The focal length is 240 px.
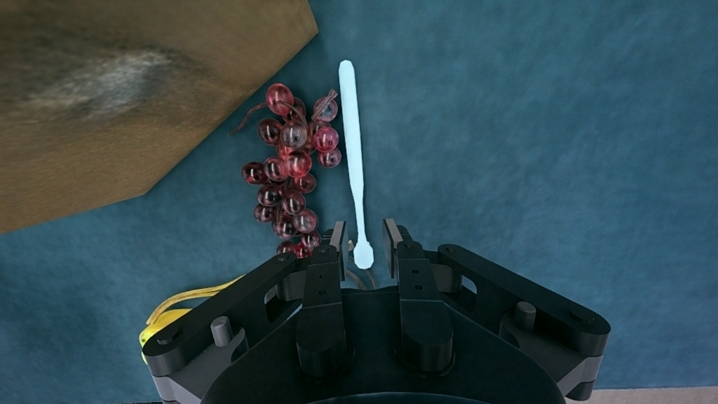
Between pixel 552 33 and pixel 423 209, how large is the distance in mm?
178

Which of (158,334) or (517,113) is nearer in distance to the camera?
(158,334)

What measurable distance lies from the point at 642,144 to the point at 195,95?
0.372 metres

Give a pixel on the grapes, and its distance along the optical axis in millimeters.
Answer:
[274,196], 179 millimeters

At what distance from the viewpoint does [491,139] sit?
0.217 metres

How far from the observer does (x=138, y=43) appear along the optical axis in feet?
0.319

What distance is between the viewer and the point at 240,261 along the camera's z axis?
0.829 feet

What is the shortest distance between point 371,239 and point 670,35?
303 mm

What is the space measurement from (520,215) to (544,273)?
76 mm

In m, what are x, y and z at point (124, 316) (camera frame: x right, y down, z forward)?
(-0.271, 0.132, 0.273)

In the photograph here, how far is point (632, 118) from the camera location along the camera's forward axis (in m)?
0.212

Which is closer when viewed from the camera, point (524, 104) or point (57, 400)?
point (524, 104)

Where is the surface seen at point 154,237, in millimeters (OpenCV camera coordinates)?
(-212, 37, 245)

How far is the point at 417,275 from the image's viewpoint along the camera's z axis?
3.26 inches

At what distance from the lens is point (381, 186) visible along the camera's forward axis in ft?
0.753

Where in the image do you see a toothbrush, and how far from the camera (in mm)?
[347, 83], 198 mm

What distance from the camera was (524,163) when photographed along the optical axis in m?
0.223

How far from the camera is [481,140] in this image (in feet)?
0.713

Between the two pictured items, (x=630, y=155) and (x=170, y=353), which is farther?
(x=630, y=155)
